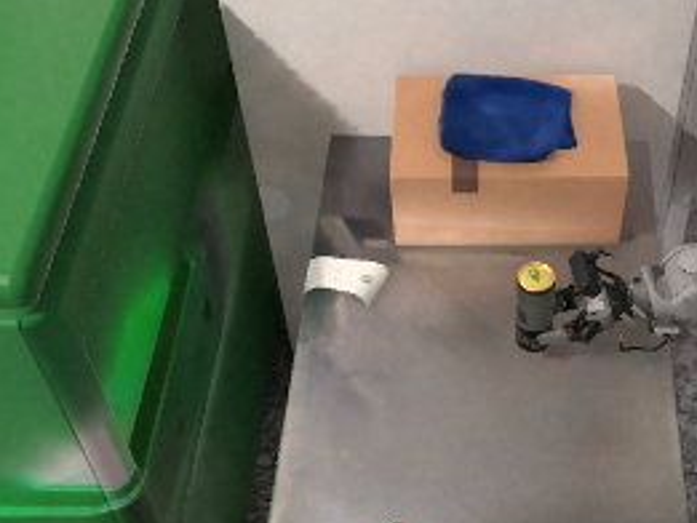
Q: The blue cloth near 506,132 — depth, in m?
A: about 1.79 m
Q: Pixel 268,486 vs the brown cardboard box near 447,196: is the first one nearer the camera?
A: no
Q: Which has the lower depth value, pixel 575,110 or the gold topped can near 538,281?
A: the gold topped can near 538,281
Q: Could you estimate how far pixel 174,390 is from the camera, in m?
A: about 1.94 m
Q: Give the depth of the white paper receipt near 348,270 relative to the camera. [m]
A: about 1.85 m
Q: Between the blue cloth near 506,132 and the gold topped can near 538,281, how far is it, in m?
A: about 0.32 m
Q: The brown cardboard box near 447,196 from the white paper receipt near 348,270, distance, in m?
A: about 0.21 m
